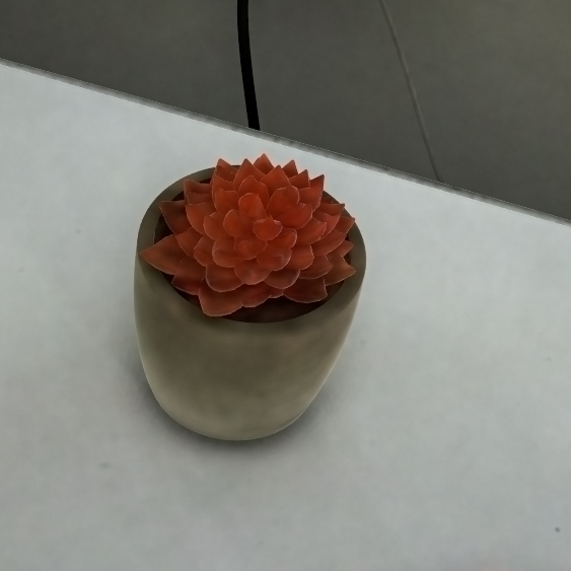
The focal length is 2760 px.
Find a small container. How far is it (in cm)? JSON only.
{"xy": [272, 331], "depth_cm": 71.5}
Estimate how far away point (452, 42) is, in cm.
132.3
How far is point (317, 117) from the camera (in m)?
1.384
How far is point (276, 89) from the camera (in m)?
1.378
